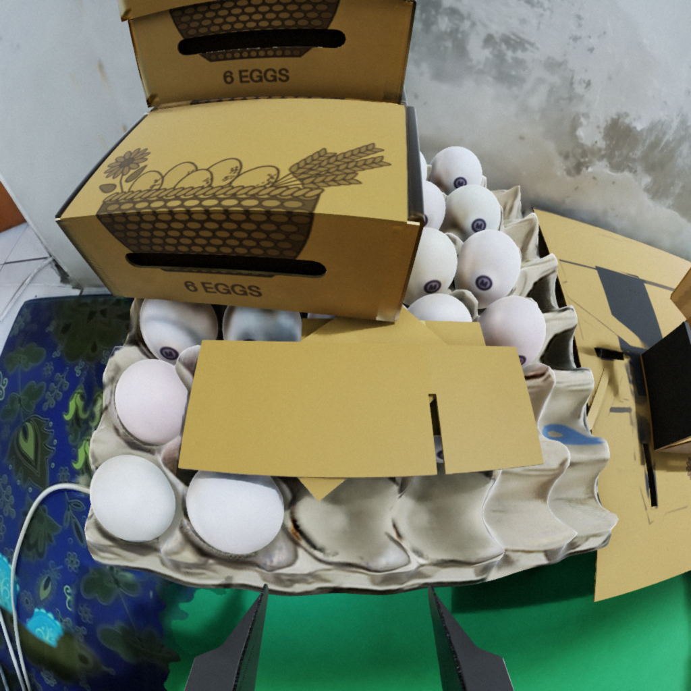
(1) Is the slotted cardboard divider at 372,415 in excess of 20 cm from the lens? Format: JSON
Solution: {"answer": false}
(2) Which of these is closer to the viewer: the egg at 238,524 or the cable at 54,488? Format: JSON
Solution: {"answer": "egg"}
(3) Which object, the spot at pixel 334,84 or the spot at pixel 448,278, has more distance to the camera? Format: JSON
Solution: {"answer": "spot at pixel 448,278"}
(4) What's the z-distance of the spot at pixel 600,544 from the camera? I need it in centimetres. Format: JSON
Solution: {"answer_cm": 15.0}
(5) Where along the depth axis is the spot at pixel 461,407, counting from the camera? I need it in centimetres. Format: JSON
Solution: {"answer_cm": 13.6}
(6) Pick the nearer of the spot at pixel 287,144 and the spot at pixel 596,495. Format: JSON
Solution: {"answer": "spot at pixel 287,144"}
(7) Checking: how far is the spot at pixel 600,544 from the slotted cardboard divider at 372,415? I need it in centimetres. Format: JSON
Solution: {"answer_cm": 17.2}
